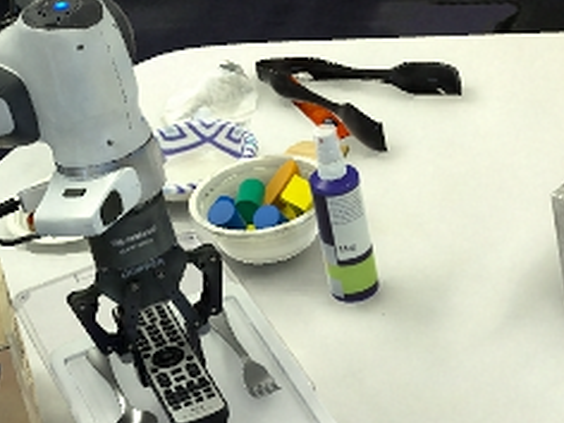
How much depth separates the spray bottle at [340, 182] from point [345, 48]? No need to be exact. Answer in a sentence.
Answer: Relative to the spray bottle at [340, 182], point [345, 48] is further back by 0.5 m.
how far between point [550, 94] and the spray bottle at [340, 182]
No need to be exact. Answer in a sentence.
Answer: The spray bottle at [340, 182] lies at a distance from point [550, 94] of about 0.4 m.
what is distance of the white bowl at [247, 244] to the camera
No need to be exact. Answer in a sentence.
Answer: Measured from the camera, the white bowl at [247, 244] is 2.5 m away.
Tell me the distance between the camera and point [106, 362]. No need to be exact. Tell me briefly.
Answer: From the lens, point [106, 362] is about 2.2 m away.
How far does point [476, 204] lie from the point of view of this shot? No need to be exact. Tell me briefly.
Answer: The depth at point [476, 204] is 2.5 m.
